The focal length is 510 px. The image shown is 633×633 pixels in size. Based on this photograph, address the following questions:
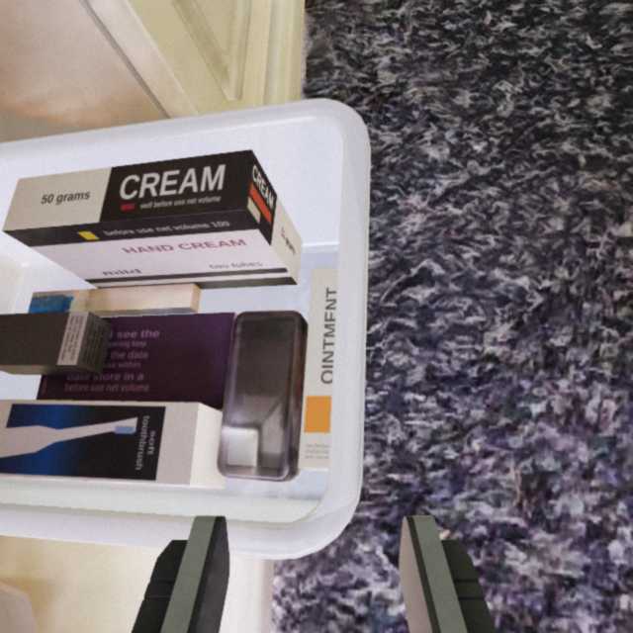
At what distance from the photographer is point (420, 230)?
16.95 inches

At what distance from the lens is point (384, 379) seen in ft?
1.293

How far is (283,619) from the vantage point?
1.147 feet

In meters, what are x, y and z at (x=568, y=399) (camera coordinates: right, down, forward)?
(0.175, 0.058, 0.357)

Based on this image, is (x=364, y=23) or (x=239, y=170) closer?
(x=239, y=170)

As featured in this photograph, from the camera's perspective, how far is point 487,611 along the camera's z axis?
0.105 meters

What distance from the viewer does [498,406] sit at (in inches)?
14.44

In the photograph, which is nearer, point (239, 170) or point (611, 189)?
point (239, 170)

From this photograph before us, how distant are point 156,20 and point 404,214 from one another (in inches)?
9.73

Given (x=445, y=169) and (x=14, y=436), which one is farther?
(x=445, y=169)

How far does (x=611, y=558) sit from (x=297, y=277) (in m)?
0.265

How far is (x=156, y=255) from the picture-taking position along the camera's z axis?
0.314 meters

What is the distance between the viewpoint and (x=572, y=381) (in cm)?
36.0

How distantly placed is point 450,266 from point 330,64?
25.2cm

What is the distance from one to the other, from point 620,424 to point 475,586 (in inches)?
11.36

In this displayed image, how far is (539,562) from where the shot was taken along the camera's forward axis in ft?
1.072

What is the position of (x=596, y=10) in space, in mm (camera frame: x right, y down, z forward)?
(256, -279, 467)
